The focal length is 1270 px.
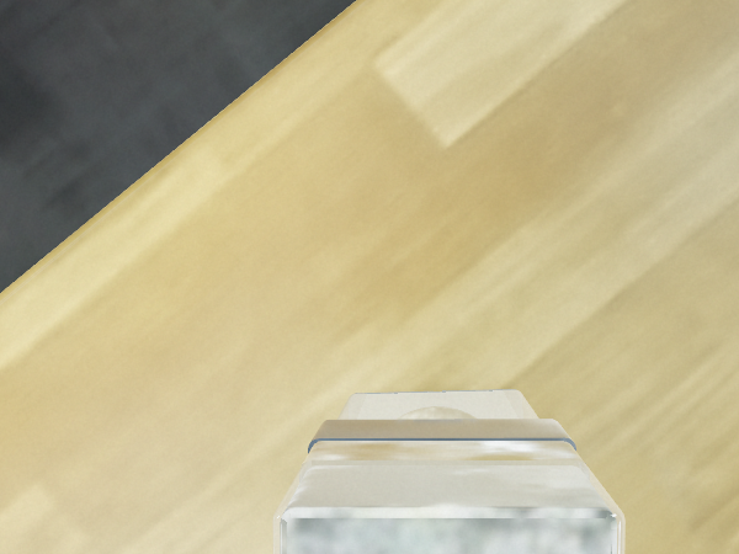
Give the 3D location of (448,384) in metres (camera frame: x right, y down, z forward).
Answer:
(0.020, 0.027, 0.313)

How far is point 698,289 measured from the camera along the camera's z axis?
309 mm

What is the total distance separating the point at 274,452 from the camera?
315 millimetres

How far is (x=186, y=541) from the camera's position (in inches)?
12.45

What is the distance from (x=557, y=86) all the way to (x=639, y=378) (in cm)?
7.5

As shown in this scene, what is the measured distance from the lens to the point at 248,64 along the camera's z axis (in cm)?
103.5

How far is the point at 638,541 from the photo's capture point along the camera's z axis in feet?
1.021

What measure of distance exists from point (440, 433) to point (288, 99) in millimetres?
119

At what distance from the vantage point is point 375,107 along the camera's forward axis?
1.024ft

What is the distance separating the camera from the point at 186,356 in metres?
0.315

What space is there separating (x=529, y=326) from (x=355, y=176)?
5.7cm

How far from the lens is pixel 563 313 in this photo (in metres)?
0.311

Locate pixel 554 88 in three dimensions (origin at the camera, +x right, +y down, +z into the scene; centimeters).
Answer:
(4.5, -4.6, 31.0)

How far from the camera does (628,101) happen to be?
1.015 feet

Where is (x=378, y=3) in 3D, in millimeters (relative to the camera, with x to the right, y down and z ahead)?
(2, -67, 312)

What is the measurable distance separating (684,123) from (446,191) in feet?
0.198
